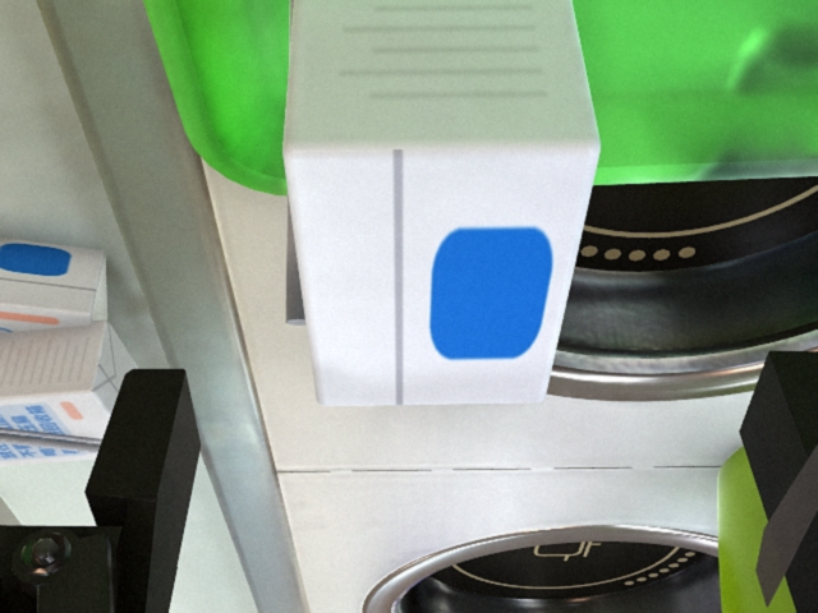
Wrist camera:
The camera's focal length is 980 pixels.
Q: How much approach distance remains between the fingertips and point (586,325)?
A: roughly 7.0 in
Q: If the jaws kept going straight ahead, would they pass within 2 in of point (775,93)?
A: no
Q: From the fingertips, how far forward (along the gripper axis) is the milk carton at (482,210)?
A: roughly 0.8 in
Q: How far is point (775,93) in front of your fingers, counting only the direction they point?
A: roughly 5.2 in
Q: Work out how far left or right point (389,323) is from the claw.
A: left 0.4 in
Q: How far to the side of the end effector does point (586,325) lie?
A: right 2.3 in
